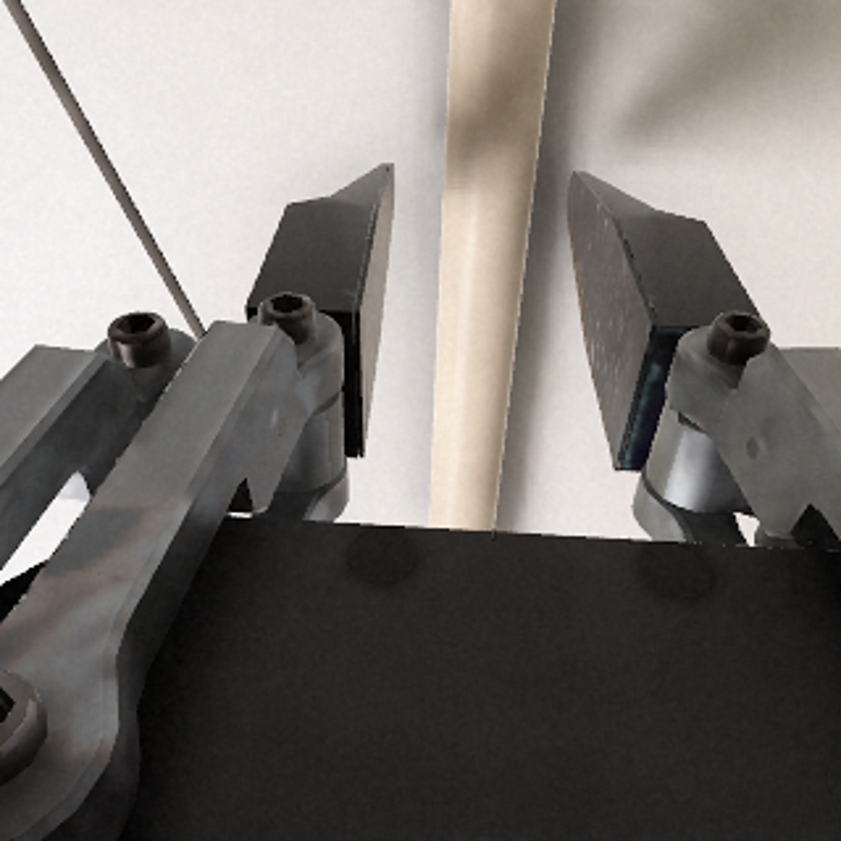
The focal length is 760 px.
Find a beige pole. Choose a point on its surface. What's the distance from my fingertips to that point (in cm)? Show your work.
Where the fingertips would meet: pixel (481, 184), depth ≈ 13.1 cm
Beige pole: pixel (487, 156), depth ≈ 12.3 cm
Forward = object depth − fingertip depth = 12.3 − 13.1 = -0.8 cm
Right of the fingertips ≈ 0.0 cm
Down from the fingertips ≈ -0.2 cm
Distance = √(forward² + right² + down²) = √((-0.8)² + 0.0² + (-0.2)²) = 0.8 cm
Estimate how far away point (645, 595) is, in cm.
4.9
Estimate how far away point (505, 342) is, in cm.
14.6
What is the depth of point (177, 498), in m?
0.046
